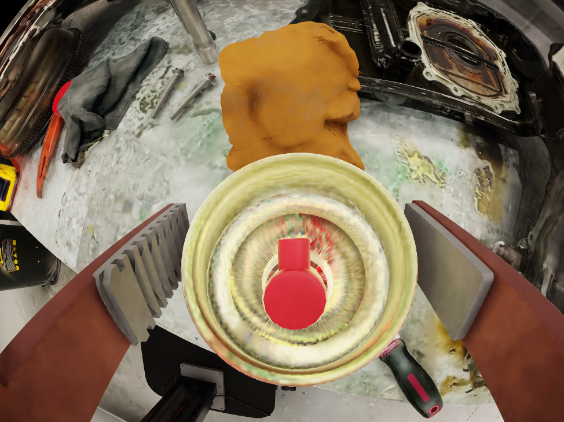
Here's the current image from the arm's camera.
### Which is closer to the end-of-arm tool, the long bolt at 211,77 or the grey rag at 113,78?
The long bolt is the closer one.

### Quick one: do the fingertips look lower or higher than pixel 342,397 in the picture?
In the picture, the fingertips appear higher than pixel 342,397.

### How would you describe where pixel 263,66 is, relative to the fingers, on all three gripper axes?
1.8 cm to the left, 6.6 cm up and 7.2 cm forward, gripper frame.

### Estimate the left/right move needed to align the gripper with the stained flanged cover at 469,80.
Something like 20.7 cm to the right.

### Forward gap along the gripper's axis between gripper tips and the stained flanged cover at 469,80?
Around 19.1 cm to go.

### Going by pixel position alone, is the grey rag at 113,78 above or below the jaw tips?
In the photo, the grey rag at 113,78 is above the jaw tips.

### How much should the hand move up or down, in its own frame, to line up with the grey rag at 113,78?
The up/down move of the end effector in its own frame that lines it up with the grey rag at 113,78 is 12.1 cm up.

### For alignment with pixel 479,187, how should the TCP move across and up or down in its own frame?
The in-plane displacement from the gripper axis to pixel 479,187 amounts to 19.7 cm to the right and 1.4 cm down.

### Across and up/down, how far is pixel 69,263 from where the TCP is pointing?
29.1 cm to the left and 9.7 cm down, roughly.

